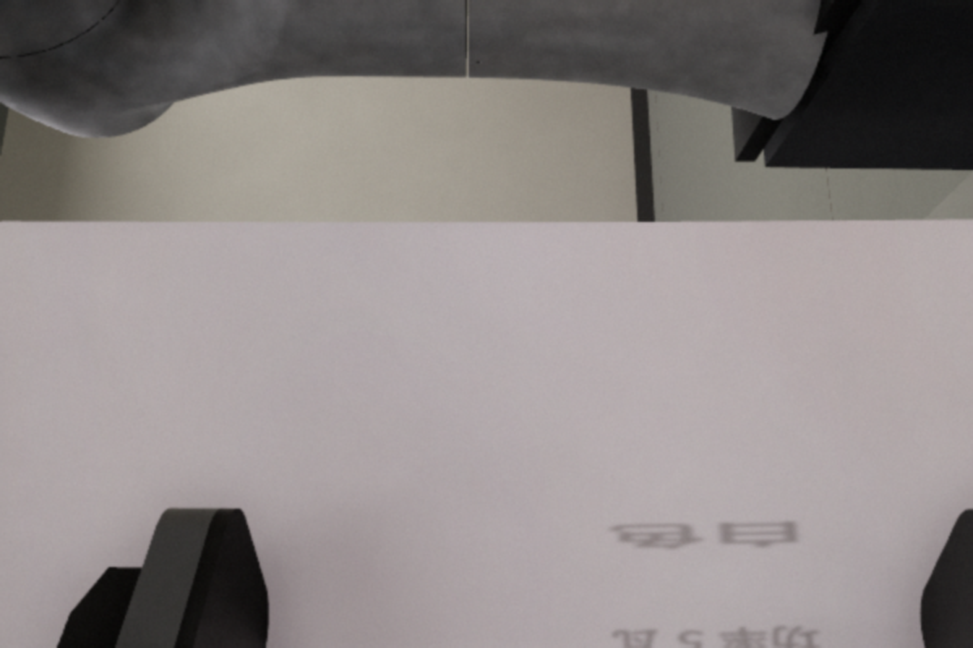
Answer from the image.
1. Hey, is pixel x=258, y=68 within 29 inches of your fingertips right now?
yes
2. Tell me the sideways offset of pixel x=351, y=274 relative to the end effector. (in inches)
That's 1.2 inches to the left.
